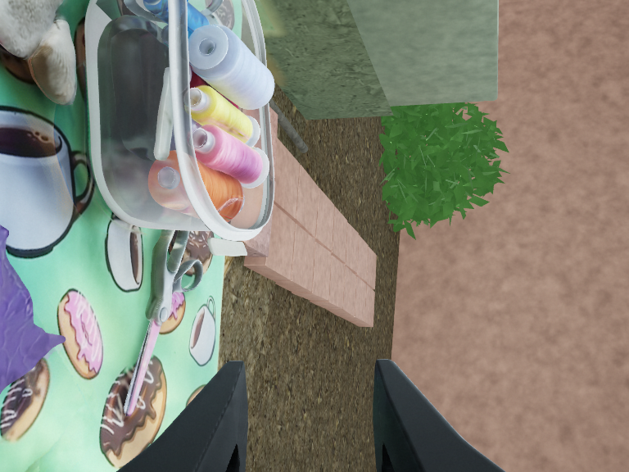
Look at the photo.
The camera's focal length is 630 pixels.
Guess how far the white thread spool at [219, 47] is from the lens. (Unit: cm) 32.4 centimeters.
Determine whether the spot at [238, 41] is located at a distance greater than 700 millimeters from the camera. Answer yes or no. No.
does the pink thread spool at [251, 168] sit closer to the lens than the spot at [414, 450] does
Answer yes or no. No.
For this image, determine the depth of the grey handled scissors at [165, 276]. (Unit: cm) 38.2 centimeters.
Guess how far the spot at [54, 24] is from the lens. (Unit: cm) 29.2 centimeters.
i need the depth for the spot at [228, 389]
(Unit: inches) 3.9 inches.
